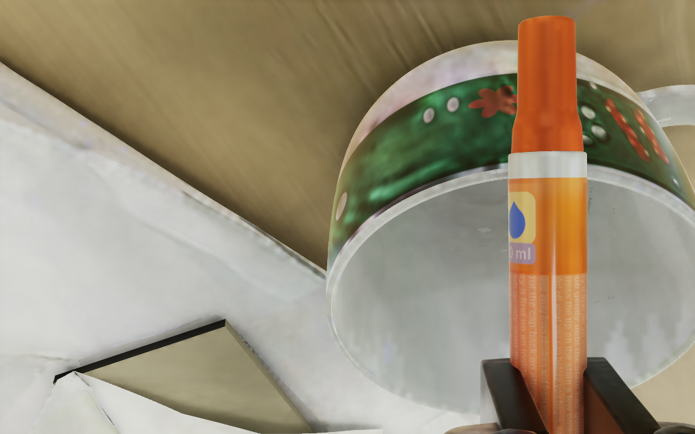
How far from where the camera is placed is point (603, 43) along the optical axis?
0.267 metres

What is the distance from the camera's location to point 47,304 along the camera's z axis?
1.019ft

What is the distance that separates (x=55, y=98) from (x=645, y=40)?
215 millimetres

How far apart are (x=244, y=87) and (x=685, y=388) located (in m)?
0.295

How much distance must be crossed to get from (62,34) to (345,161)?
4.49 inches

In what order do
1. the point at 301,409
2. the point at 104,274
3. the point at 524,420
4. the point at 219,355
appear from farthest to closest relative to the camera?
the point at 301,409 → the point at 219,355 → the point at 104,274 → the point at 524,420

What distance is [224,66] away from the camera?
0.915 feet

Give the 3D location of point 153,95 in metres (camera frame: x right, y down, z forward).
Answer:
(-0.075, -0.046, 0.290)

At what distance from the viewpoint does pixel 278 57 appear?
0.276 meters

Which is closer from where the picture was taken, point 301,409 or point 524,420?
point 524,420

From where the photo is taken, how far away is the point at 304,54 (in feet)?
0.900

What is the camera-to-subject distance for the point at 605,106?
8.48 inches

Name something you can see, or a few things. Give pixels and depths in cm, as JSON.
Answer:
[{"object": "orange marker", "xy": [562, 272], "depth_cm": 15.2}]

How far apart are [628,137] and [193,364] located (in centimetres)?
21.7

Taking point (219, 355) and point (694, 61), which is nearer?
point (694, 61)

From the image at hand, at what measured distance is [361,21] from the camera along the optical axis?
0.264 m

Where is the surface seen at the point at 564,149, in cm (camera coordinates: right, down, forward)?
(4.4, -1.4, 15.2)

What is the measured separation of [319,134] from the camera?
0.983 ft
